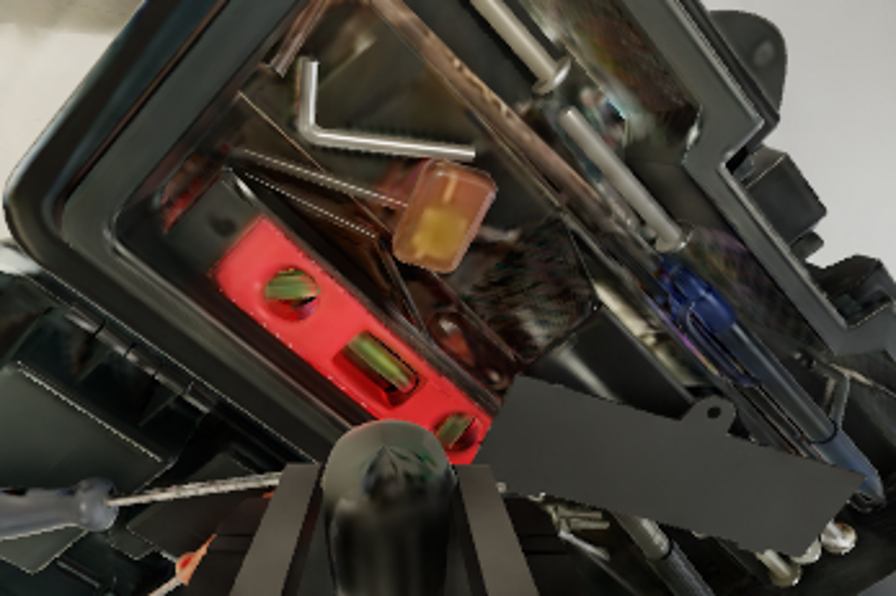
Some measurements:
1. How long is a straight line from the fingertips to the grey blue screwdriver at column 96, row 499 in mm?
~161 mm
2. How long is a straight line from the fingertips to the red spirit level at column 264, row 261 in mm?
~109 mm
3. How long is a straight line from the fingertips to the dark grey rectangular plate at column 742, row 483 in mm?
~132 mm
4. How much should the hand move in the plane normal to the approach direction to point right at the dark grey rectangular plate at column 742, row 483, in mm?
right by 96 mm and down by 29 mm
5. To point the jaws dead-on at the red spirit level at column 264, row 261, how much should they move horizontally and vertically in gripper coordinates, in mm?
left by 35 mm and up by 30 mm
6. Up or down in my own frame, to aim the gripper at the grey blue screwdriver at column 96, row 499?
down
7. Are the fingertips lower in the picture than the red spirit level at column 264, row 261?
yes
